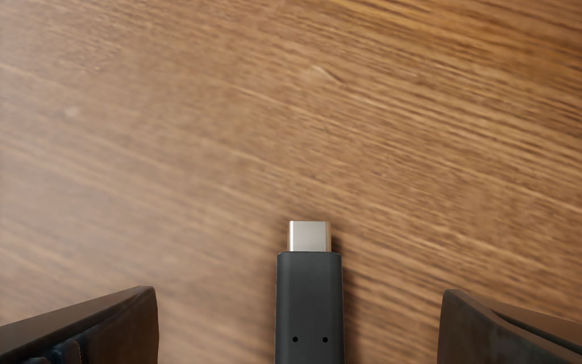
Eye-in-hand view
sideways offset the black charging plug at x=311, y=286 vs gripper
[centimetres] Answer in JSON. Positive means right.
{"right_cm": 0.3}
what move, relative to the hand itself, reaches the surface at x=578, y=22
[centimetres] Answer in JSON. Positive means right and up and forward.
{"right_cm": 6.9, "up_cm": 4.0, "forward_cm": 7.2}
Does the TCP fall short of the surface at x=306, y=335 after 3.5cm along its heading? Answer in JSON.
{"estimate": false}
Estimate how far the surface at x=285, y=285 sits to the left or right of the gripper tips. [centimetres] Answer in JSON. Positive means right.
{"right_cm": -0.2}
Quick check: fingertips to the black charging plug at x=311, y=286, along the approach axis, how far? [centimetres] Answer in JSON.
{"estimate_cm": 2.0}
What's the left-right separation from the fingertips to the surface at x=306, y=335? [centimetres] Answer in JSON. Count right as positive.
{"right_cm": 0.2}
How far away from the viewer does the surface at x=285, y=285 sit? [centimetres] Answer in JSON.
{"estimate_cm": 9.4}
